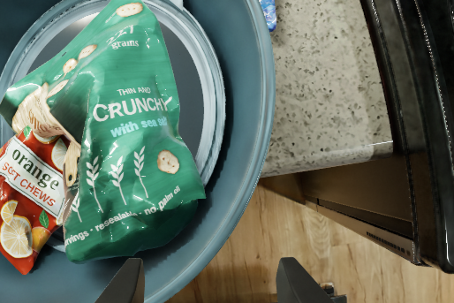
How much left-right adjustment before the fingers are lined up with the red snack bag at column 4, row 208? Left 5.9 inches.
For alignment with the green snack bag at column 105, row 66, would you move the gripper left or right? Left.
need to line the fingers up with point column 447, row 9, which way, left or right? Right.
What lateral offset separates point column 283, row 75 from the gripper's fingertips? Right 2.8 inches.
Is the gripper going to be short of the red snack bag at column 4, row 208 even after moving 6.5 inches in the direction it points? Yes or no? No.
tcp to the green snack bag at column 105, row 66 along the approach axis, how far 6.0 inches.
